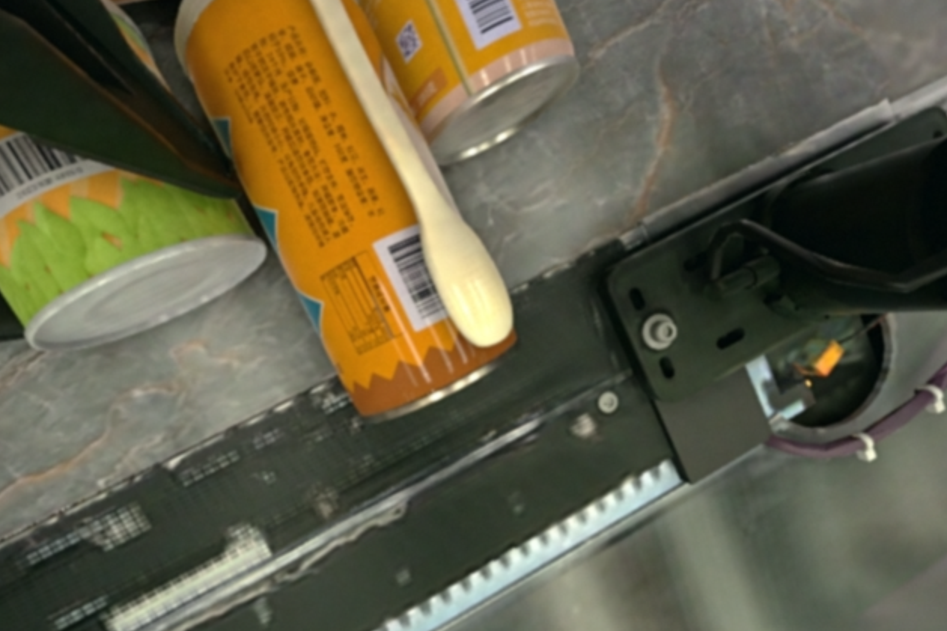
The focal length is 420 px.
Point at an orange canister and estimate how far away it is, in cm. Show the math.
Location: (303, 179)
Edges: (256, 212), (419, 129)
Apparent size = sqrt((419 - 256)^2 + (212 - 129)^2) = 183 px
Physical size: about 6.1 cm
Depth = focal length * physical size / apparent size = 420 * 6.1 / 183 = 14.0 cm
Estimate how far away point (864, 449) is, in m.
0.212
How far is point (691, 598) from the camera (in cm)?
21.9
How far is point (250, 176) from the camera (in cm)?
13.8
